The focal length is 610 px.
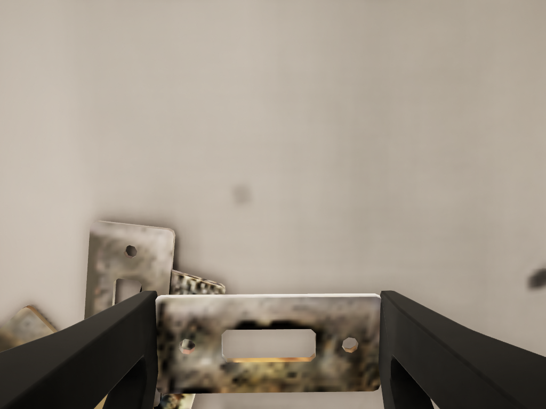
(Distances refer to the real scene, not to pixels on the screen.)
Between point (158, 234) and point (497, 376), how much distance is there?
9.6 centimetres

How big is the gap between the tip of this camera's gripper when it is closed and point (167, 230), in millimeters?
37

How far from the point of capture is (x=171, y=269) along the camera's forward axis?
0.487ft

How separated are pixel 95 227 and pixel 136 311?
0.05 meters

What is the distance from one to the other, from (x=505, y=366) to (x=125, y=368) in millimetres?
58

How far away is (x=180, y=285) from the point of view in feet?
0.49

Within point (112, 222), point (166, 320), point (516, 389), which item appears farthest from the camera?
point (112, 222)

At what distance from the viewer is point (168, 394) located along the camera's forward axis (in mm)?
155

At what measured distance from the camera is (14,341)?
0.502 ft

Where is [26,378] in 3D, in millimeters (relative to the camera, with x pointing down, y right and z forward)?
(19, -27, 67)

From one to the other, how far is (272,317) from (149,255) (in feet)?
0.14

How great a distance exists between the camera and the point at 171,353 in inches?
4.81

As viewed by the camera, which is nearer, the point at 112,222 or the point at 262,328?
the point at 262,328

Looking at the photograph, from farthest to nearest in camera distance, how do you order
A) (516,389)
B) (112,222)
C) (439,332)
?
1. (112,222)
2. (439,332)
3. (516,389)

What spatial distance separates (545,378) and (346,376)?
0.06m

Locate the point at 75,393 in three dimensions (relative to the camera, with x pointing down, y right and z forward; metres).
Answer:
(0.024, -0.025, 0.077)

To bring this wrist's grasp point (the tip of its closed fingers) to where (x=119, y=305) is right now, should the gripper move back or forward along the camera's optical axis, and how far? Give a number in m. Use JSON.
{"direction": "back", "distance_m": 0.019}

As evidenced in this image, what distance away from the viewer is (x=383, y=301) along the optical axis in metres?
0.12

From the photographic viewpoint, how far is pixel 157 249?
5.80 inches

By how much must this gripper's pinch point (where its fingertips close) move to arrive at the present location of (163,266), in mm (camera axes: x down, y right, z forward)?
(-8, -26, 23)

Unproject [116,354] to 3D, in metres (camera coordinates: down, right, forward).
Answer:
(0.023, -0.024, 0.093)

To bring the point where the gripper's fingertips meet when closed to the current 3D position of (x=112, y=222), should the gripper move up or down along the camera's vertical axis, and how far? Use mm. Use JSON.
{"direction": "up", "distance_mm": 19}

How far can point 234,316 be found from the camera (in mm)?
121

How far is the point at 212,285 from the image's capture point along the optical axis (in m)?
0.15

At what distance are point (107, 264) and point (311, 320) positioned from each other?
0.183ft

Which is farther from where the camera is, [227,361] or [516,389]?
[227,361]
